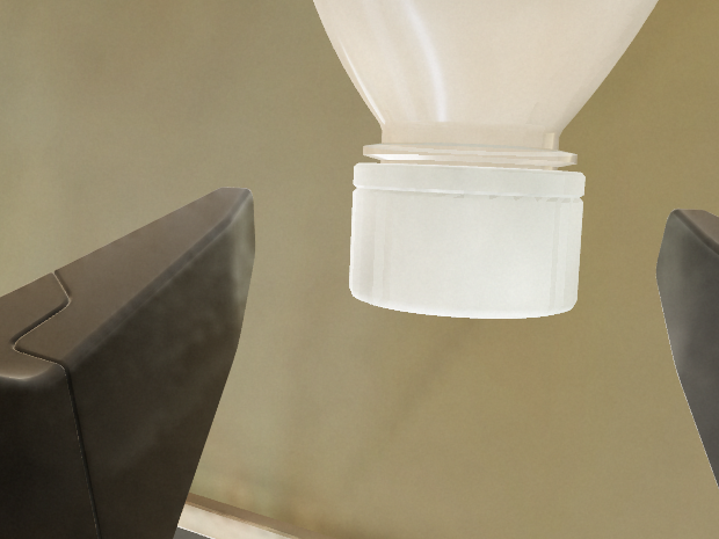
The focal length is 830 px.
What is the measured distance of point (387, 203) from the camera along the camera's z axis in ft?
0.350

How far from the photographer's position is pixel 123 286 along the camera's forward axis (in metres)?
0.075

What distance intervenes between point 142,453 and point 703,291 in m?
0.063

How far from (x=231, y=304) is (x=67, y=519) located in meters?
0.038

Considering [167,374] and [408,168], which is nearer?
[167,374]

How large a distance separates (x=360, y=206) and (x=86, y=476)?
0.185 feet

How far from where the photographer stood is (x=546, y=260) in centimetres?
10.5

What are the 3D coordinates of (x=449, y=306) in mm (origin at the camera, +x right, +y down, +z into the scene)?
(11, 5, 104)

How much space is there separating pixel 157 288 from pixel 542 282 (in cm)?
5.1

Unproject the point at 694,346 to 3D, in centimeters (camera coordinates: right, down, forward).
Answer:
(3.9, 0.9, 9.7)

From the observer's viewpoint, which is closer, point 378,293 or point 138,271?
point 138,271

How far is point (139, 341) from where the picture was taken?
0.242ft

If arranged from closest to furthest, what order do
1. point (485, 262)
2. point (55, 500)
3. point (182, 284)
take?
point (55, 500)
point (182, 284)
point (485, 262)

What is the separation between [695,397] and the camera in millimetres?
97

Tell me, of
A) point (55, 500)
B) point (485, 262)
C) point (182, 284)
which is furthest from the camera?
point (485, 262)

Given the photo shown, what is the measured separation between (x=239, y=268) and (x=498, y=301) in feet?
0.106

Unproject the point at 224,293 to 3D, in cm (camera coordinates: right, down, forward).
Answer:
(-1.6, 0.3, 9.6)

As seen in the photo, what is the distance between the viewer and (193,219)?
0.094m

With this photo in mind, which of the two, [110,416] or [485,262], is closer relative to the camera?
[110,416]

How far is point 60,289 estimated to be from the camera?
7.4cm

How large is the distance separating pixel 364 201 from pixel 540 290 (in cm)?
2.6

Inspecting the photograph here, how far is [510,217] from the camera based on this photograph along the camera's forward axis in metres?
0.102

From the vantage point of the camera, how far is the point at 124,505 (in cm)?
7.5
